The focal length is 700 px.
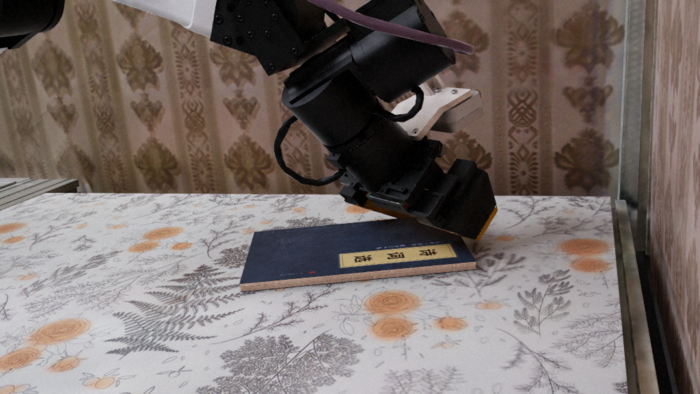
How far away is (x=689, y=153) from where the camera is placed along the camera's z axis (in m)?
0.445

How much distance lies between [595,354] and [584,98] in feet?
1.416

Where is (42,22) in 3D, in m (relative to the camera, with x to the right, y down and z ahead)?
(-0.271, -0.154, 0.620)

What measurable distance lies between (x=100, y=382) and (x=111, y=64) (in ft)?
2.040

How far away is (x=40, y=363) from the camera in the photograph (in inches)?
18.13

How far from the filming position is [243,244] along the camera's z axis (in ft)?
2.162

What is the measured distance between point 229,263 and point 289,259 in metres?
0.062

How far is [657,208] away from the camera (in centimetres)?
63.2

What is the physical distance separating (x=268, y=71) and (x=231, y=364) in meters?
0.211

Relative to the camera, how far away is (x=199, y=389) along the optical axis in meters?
0.411

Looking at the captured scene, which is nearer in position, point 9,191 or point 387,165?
point 387,165

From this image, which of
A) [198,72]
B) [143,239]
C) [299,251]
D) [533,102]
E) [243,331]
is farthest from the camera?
[198,72]

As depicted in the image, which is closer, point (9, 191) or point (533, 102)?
point (533, 102)

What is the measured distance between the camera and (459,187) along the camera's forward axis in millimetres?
561

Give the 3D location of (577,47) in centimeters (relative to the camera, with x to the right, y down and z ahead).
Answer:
(24.7, -16.2, 76.3)

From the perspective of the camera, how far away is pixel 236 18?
20.02 inches

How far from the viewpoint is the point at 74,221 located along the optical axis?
0.787 m
